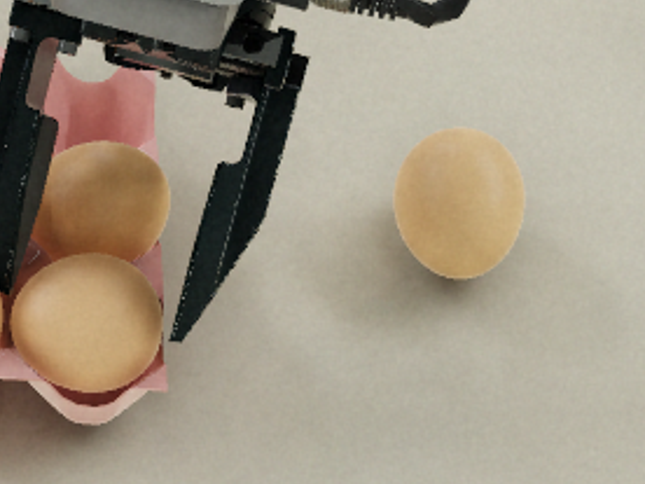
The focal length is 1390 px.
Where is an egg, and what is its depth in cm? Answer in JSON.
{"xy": [120, 316], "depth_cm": 39.5}
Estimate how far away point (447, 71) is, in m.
0.546
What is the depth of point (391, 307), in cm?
47.2
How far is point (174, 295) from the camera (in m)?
0.469
